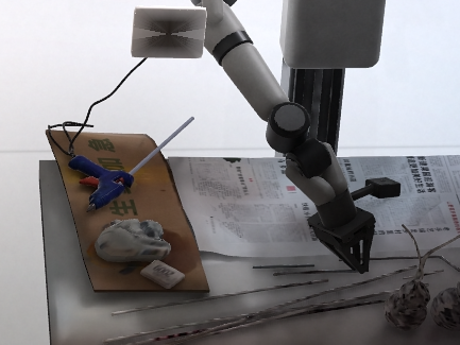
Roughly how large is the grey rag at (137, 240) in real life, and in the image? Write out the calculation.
Real size ≈ 10.8 cm
Edge pixels: (96, 240), (164, 240)
Size in pixels = 164 - 96 = 68 px
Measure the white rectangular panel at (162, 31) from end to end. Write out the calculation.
Real size ≈ 10.9 cm
Edge pixels: (131, 31), (205, 32)
Size in pixels = √((205 - 131)² + (32 - 31)²) = 74 px
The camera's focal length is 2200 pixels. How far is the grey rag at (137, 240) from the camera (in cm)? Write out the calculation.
Depth = focal length × real size / size in pixels = 2200 × 10.8 / 68 = 349.4 cm
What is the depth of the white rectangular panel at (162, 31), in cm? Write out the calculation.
Depth = focal length × real size / size in pixels = 2200 × 10.9 / 74 = 324.1 cm
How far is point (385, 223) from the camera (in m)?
3.595
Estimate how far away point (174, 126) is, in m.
5.180
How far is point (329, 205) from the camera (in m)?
3.358
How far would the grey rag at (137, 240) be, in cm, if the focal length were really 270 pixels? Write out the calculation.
Depth = focal length × real size / size in pixels = 270 × 10.8 / 68 = 42.9 cm
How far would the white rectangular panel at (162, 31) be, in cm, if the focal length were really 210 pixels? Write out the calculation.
Depth = focal length × real size / size in pixels = 210 × 10.9 / 74 = 30.9 cm
